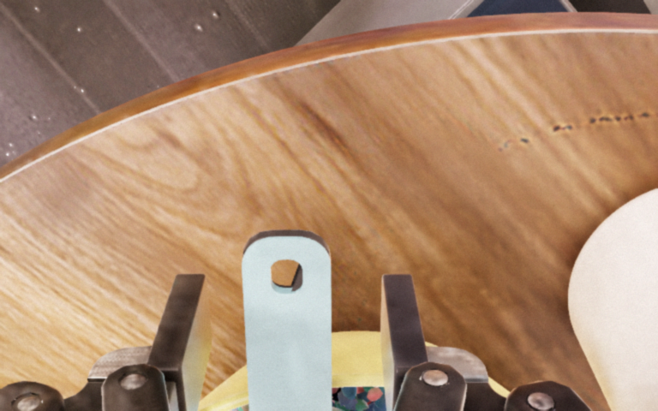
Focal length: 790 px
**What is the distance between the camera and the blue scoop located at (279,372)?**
20.0 centimetres

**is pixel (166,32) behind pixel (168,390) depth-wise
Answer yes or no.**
yes

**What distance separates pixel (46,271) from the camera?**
27.2 centimetres

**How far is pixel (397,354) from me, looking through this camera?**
15.9 centimetres

